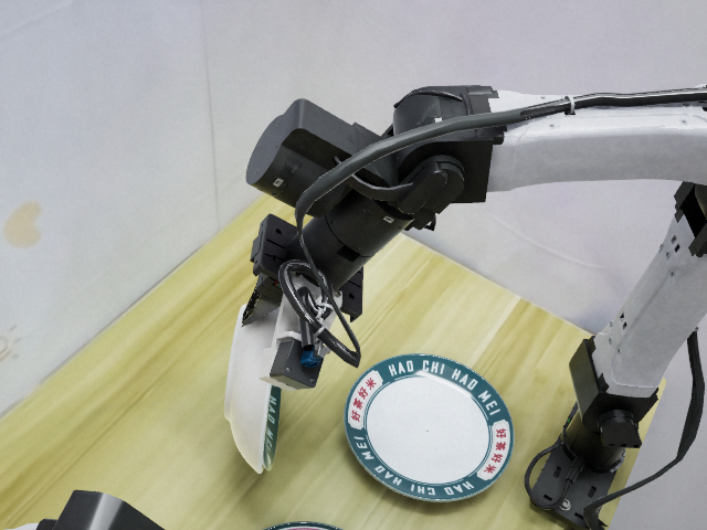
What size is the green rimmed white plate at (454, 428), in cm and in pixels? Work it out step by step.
Actual size ≈ 18.7 cm
Edge pixels: (350, 388), (506, 466)
Size in pixels = √((506 − 350)² + (466 − 388)²) = 174 px
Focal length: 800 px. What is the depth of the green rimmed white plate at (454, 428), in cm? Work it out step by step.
Depth = focal length × actual size / size in pixels = 800 × 18.7 / 174 = 86.0 cm
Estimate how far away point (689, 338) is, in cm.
74.0
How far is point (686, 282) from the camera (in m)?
0.655
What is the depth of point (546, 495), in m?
0.835
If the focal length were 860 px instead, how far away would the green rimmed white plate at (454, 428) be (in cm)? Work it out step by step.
Depth = focal length × actual size / size in pixels = 860 × 18.7 / 174 = 92.4 cm
